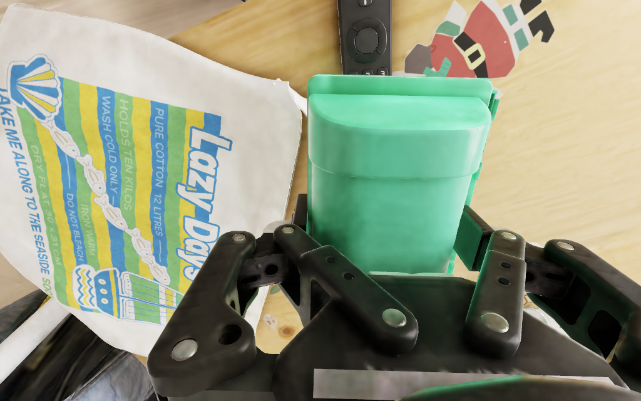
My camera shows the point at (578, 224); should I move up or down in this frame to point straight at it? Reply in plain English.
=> Aiming the end effector at the point at (578, 224) requires, in the camera image, a move down.
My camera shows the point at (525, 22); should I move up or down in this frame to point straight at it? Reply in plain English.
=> Aiming the end effector at the point at (525, 22) requires, in the camera image, a move up.
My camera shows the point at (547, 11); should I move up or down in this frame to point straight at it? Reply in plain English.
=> Aiming the end effector at the point at (547, 11) requires, in the camera image, a move up.
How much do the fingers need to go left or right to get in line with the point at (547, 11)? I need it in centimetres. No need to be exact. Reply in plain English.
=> To line the gripper up with the point at (547, 11), it needs to move 13 cm to the right.
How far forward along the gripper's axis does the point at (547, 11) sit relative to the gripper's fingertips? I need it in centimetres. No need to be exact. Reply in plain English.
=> The forward distance from the fingertips along the approach axis to the point at (547, 11) is 10 cm.
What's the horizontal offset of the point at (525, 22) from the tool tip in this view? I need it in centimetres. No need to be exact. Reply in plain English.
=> Laterally, the point at (525, 22) lies away from the gripper tips by 12 cm to the right.
